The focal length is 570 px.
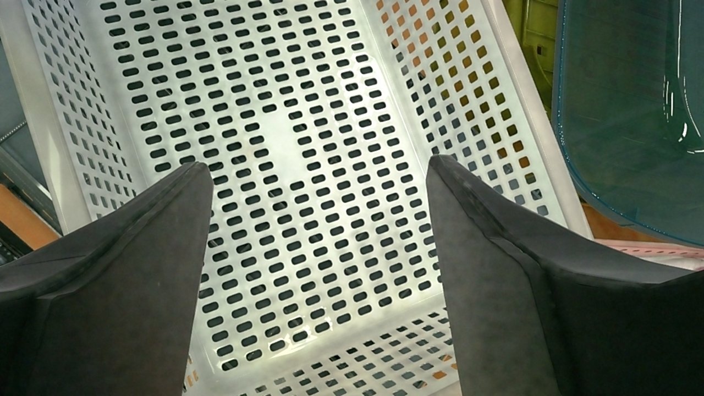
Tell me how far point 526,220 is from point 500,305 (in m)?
0.016

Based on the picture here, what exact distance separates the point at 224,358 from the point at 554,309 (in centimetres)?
31.6

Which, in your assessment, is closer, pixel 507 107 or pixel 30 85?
pixel 30 85

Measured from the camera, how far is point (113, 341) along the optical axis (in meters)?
0.090

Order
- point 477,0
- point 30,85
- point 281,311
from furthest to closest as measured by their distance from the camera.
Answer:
point 281,311 > point 477,0 > point 30,85

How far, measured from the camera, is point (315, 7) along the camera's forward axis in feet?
1.374

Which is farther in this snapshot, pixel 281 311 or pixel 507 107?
pixel 281 311

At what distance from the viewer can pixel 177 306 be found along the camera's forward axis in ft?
0.405

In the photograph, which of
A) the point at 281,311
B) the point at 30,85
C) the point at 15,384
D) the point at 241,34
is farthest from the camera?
the point at 241,34

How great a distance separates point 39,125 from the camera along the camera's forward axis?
25.9 cm

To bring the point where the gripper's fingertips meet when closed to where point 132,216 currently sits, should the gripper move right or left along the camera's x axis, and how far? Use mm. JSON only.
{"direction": "left", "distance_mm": 32}

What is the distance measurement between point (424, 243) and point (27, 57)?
0.894 ft

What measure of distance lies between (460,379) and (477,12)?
274mm

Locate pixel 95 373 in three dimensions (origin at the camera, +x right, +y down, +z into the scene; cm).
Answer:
(-3.8, 2.6, 8.5)

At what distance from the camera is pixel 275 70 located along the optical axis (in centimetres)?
40.0

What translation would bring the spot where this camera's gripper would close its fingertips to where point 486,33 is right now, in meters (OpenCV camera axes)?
(0.090, -0.088, 0.204)

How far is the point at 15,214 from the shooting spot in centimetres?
49.2

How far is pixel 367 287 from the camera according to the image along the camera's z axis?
39.2 centimetres

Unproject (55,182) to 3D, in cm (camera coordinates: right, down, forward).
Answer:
(-13.3, -0.7, 25.7)

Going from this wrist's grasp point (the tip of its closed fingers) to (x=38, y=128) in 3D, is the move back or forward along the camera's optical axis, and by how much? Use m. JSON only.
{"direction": "forward", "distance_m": 0.116}

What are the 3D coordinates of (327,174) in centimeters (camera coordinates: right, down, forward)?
(-1.7, -1.7, 39.7)

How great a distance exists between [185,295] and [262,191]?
0.256 meters

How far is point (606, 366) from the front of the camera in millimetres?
61

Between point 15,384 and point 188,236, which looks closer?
point 15,384

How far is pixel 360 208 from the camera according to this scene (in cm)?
40.0

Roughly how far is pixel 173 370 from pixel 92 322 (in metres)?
0.042

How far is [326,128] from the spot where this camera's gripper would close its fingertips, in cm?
26.3
